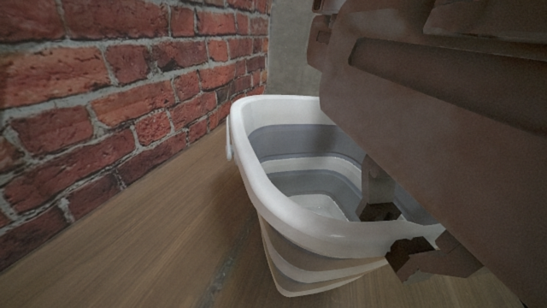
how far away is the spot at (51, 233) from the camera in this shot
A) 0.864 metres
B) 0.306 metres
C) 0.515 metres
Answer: B)
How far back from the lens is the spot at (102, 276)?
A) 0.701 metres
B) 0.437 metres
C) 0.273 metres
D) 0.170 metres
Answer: C)
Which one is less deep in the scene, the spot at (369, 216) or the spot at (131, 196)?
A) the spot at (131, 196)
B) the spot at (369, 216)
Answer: B)
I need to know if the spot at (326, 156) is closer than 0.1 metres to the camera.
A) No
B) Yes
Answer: A)
